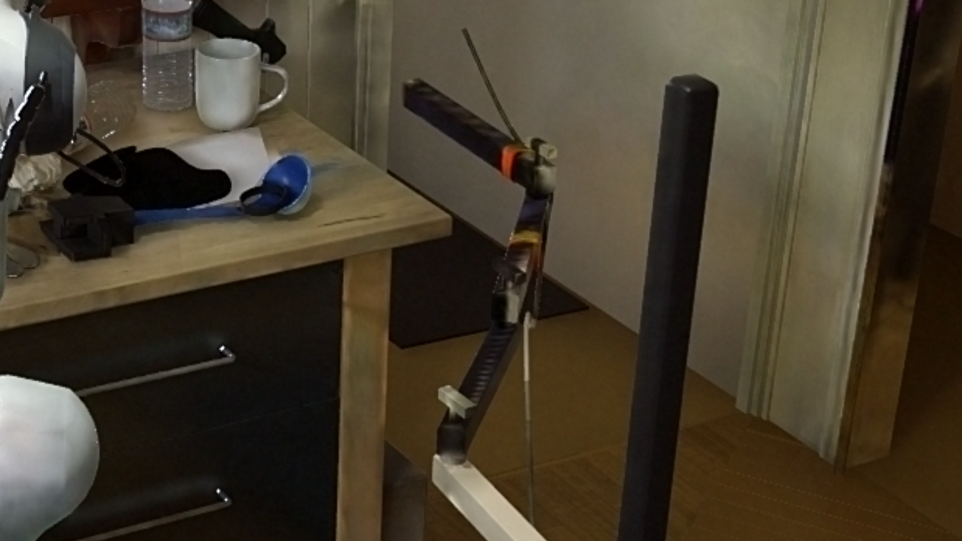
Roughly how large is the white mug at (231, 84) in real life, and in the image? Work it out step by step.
Real size ≈ 11.7 cm
Edges: (195, 84), (288, 84)
Size in pixels = 288 - 195 = 93 px
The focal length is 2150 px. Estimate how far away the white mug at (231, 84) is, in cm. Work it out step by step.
Distance from the camera = focal length · real size / size in pixels = 2150 · 11.7 / 93 = 270.5 cm
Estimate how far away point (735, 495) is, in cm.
378.8
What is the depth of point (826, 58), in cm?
370.5
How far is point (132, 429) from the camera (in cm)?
244.6
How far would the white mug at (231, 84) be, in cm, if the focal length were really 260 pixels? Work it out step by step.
Distance from the camera = focal length · real size / size in pixels = 260 · 11.7 / 93 = 32.7 cm
